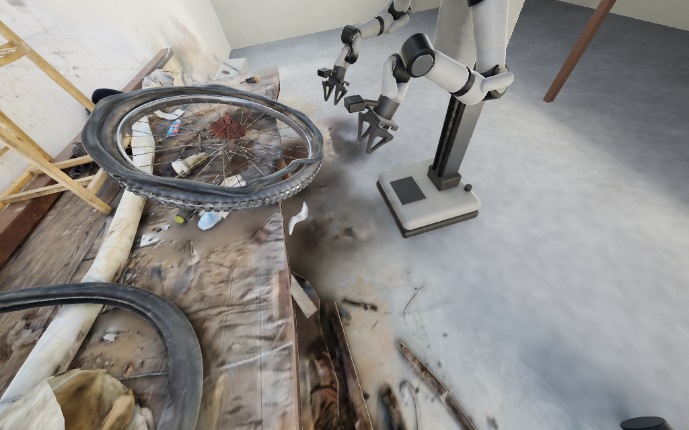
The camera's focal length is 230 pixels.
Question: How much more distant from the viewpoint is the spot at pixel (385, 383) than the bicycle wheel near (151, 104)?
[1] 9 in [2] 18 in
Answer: [1]

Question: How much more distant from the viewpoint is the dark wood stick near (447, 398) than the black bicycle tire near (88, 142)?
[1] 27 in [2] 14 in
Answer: [2]

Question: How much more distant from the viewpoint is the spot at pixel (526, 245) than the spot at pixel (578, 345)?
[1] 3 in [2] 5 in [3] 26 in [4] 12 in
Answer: [4]

